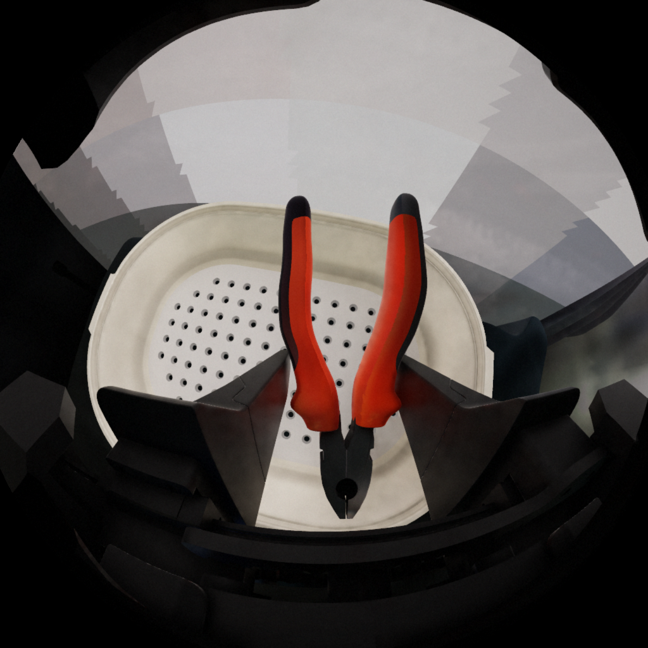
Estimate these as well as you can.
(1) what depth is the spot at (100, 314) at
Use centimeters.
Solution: 14.6 cm
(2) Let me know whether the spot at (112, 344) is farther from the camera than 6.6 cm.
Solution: Yes
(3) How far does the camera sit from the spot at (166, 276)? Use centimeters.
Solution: 20.0 cm
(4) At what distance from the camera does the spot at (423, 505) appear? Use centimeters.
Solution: 11.5 cm
